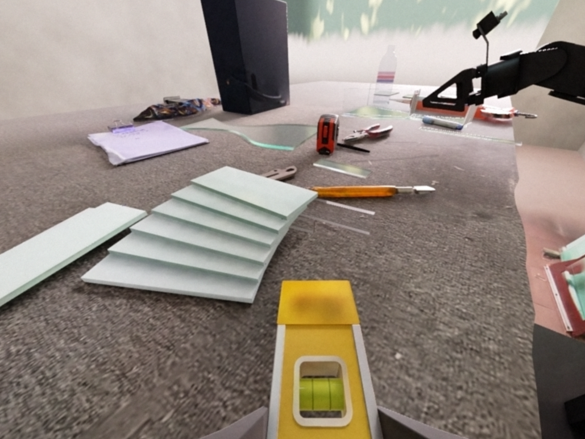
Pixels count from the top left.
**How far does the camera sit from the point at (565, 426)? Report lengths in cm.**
42.0

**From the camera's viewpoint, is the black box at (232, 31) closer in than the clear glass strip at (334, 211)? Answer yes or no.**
No.

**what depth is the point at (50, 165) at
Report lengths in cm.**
44.5

